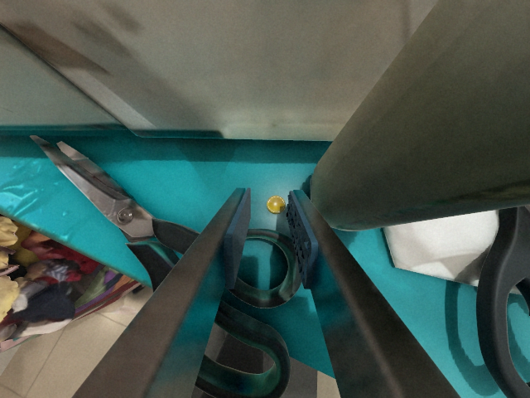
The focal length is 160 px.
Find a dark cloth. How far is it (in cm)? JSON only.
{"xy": [45, 287], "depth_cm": 51.5}
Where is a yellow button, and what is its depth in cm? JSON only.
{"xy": [272, 206], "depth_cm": 11.6}
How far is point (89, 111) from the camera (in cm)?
9.5
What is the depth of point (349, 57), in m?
0.066
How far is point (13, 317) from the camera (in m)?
0.458
